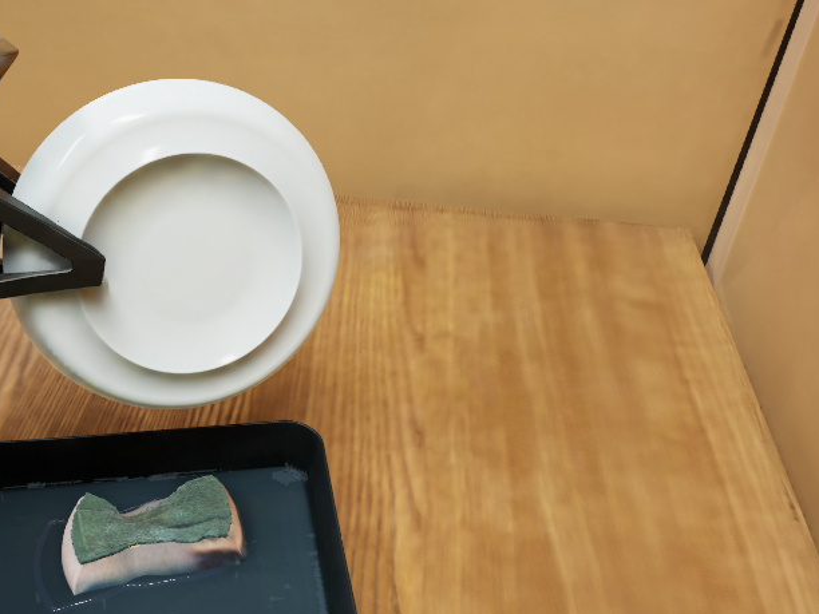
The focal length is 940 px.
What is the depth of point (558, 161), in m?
0.85
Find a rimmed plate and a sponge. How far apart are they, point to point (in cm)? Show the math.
Rimmed plate: at (201, 302), depth: about 50.5 cm
Sponge: at (216, 525), depth: about 53.9 cm
Difference in the image plane: about 12.5 cm
Depth difference = 53.9 - 50.5 = 3.4 cm
Total distance = sqrt(difference in the image plane^2 + depth difference^2) = sqrt(12.5^2 + 3.4^2) = 13.0 cm
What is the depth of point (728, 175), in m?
0.85
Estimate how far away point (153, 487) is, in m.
0.58
